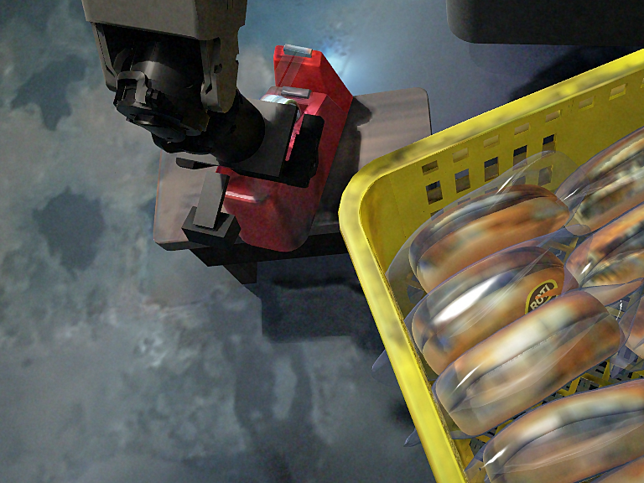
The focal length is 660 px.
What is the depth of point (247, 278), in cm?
92.5
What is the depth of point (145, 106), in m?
0.445
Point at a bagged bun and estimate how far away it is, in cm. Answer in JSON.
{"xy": [542, 359], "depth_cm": 47.2}
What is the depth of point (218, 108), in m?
0.463
